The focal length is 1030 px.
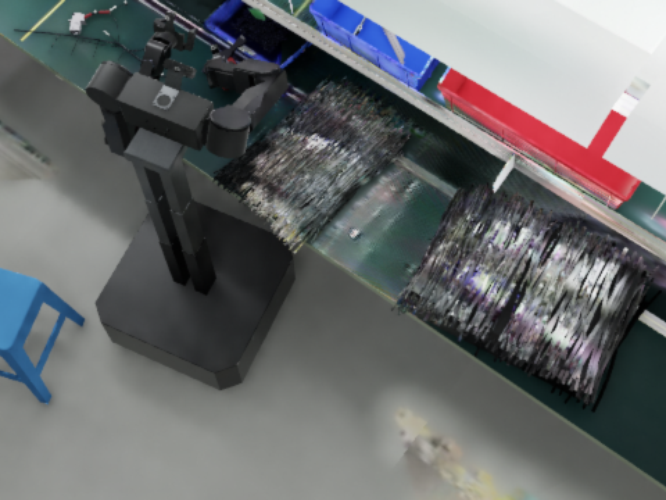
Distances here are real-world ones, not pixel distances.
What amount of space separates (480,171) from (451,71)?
55.9cm

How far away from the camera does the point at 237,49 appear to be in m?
3.742

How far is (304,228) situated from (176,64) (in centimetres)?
72.6

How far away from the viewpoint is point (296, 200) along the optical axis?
344.3 centimetres

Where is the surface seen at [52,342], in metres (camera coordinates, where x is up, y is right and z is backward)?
(-0.350, -1.067, -3.915)

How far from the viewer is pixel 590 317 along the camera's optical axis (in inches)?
122.08

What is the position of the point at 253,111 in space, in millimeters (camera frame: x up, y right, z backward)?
(415, -240, -3105)

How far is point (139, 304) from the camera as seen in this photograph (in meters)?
3.914

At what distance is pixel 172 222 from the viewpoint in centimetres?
356.0

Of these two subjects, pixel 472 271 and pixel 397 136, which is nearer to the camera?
pixel 472 271

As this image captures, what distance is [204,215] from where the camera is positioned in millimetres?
4075

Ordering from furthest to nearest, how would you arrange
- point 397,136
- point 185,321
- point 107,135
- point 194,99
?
point 185,321 > point 397,136 > point 107,135 > point 194,99

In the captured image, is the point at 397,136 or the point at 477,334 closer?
the point at 477,334

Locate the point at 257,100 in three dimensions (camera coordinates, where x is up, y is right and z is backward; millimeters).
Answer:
(455, -231, -3150)

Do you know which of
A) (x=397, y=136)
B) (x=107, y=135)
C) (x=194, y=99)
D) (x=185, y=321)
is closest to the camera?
(x=194, y=99)

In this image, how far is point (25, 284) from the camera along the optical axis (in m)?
3.720

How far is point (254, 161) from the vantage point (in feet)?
11.512

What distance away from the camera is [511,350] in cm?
310.4

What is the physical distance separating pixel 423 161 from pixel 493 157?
0.792ft

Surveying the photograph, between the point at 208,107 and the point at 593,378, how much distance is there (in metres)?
1.383

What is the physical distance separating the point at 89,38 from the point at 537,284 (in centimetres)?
187.8

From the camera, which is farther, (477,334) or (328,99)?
(328,99)

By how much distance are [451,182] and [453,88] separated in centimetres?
45.6
